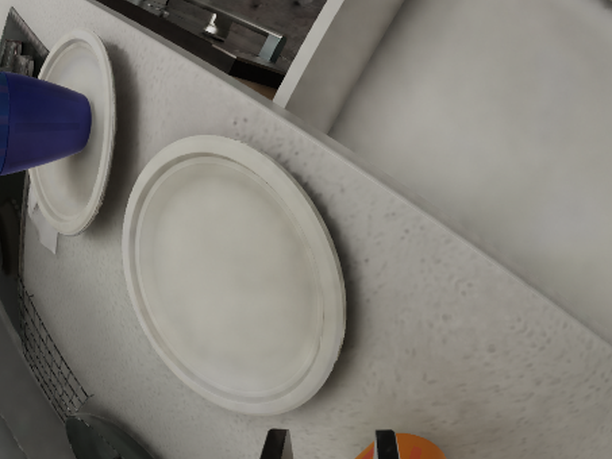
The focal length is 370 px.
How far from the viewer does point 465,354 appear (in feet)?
0.542

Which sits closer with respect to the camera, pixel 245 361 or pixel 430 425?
pixel 430 425

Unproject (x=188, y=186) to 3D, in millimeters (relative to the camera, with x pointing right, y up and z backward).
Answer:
(-75, 26, -227)

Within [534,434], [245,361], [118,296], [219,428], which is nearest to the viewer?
[534,434]

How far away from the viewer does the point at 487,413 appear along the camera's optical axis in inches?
6.45

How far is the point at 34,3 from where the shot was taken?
35.3 cm

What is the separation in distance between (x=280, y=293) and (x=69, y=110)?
21.1cm

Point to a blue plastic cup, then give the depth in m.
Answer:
(42, 108), 0.209 m

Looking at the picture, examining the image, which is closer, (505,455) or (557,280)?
(505,455)

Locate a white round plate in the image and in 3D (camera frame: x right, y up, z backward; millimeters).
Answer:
[81,50], at (-196, 146, -250)

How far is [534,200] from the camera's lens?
0.271m

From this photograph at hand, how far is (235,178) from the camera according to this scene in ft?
0.670

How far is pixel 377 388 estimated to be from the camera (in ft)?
0.630

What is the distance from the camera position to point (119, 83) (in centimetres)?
25.8

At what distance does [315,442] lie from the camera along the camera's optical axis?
0.727 ft

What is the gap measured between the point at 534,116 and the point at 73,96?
0.379m

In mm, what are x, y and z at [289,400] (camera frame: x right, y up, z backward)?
(-11, -99, -198)

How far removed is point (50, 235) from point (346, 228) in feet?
1.171

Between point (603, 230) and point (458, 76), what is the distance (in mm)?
189
